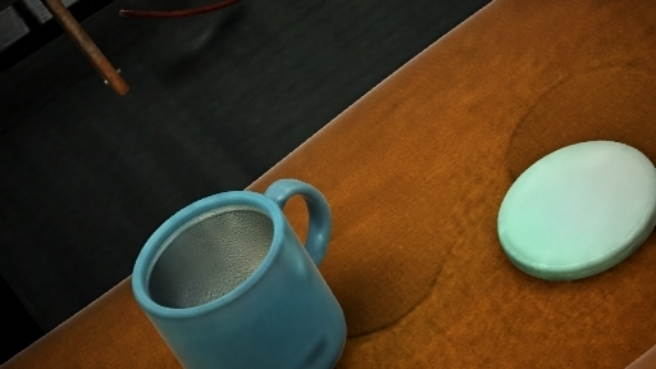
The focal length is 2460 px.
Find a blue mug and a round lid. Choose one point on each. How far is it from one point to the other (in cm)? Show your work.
Blue mug: at (236, 295), depth ≈ 116.3 cm
Round lid: at (561, 236), depth ≈ 121.3 cm
Difference across the image ≈ 16.1 cm
Depth difference = 121.3 - 116.3 = 5.0 cm
Total distance = sqrt(difference across the image^2 + depth difference^2) = sqrt(16.1^2 + 5.0^2) = 16.9 cm
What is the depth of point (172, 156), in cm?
219.7
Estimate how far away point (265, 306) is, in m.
1.174
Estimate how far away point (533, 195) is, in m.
1.240
